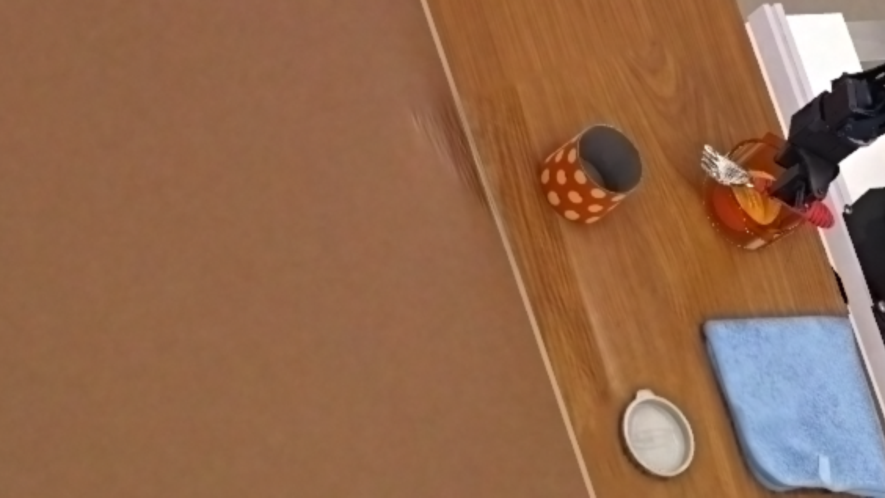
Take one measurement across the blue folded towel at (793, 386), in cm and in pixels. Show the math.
True size ≈ 14.3 cm
Opposite edges: (773, 317), (823, 488)
Apparent size = √((823 - 773)² + (488 - 317)²) = 178 px
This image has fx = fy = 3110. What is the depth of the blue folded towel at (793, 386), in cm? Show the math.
Depth = focal length · true size / apparent size = 3110 · 14.3 / 178 = 249.8 cm
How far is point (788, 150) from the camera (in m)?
2.485
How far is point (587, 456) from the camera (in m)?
2.357
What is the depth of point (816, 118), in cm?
240.8
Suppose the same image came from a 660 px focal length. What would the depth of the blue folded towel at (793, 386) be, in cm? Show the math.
Depth = focal length · true size / apparent size = 660 · 14.3 / 178 = 53.0 cm
